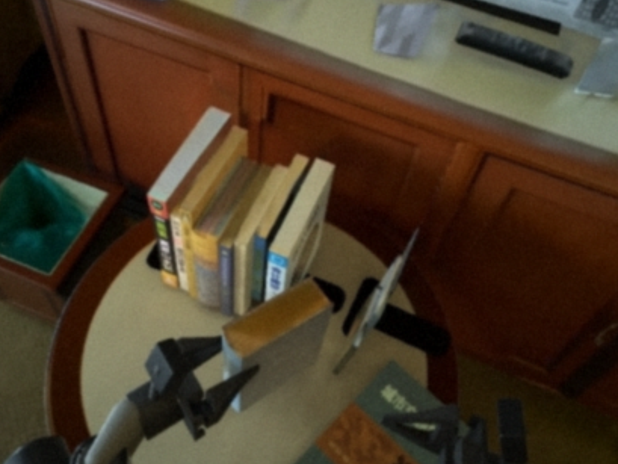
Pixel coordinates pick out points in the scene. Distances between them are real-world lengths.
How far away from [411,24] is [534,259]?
0.434 m

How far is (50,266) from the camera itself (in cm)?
143.5

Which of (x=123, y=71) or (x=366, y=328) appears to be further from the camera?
(x=123, y=71)

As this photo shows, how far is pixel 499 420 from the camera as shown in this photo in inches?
22.20

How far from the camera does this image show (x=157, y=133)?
115.2cm

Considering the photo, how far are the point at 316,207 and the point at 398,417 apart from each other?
0.997 feet

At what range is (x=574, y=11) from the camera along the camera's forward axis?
37.27 inches

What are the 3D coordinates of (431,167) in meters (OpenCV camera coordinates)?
(0.193, -0.104, 0.955)

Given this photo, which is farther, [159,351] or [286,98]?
[286,98]

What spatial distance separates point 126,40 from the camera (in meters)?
0.967

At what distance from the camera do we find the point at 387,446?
0.843 metres

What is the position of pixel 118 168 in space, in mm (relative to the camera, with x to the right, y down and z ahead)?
(-415, -139, 1309)

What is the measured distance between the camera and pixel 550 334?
116.8cm

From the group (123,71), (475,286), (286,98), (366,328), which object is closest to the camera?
(366,328)

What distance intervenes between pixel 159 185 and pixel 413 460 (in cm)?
49.5

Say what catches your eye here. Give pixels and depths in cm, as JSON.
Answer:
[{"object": "reddish-brown wooden cabinet", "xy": [568, 293], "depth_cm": 105.1}, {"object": "thick grey blue book", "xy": [283, 331], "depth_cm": 71.6}, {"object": "black remote control", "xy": [546, 62], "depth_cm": 88.4}]

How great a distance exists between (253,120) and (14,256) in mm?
668

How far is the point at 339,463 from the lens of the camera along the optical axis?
0.827 m
